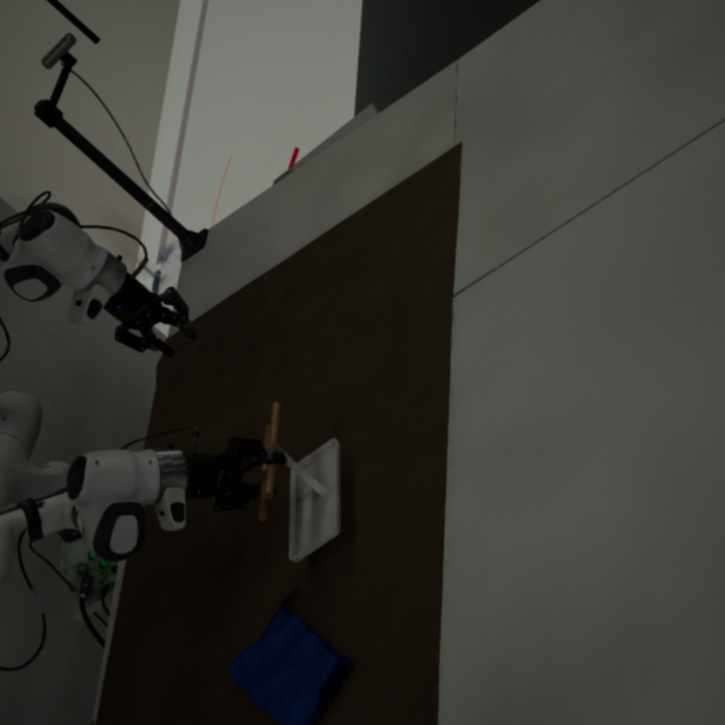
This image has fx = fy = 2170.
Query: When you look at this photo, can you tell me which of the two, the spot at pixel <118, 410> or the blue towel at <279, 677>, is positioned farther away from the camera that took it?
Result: The spot at pixel <118, 410> sits farther back.
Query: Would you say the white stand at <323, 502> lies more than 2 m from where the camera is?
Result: yes
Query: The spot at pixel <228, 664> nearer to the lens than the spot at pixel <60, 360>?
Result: yes
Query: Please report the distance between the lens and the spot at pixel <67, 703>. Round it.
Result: Looks like 4.7 m.
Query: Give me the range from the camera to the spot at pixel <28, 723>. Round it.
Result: Somewhere near 4.5 m.
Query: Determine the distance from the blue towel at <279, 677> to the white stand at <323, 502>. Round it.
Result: Roughly 0.3 m.
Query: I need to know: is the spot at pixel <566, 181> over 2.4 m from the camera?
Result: yes
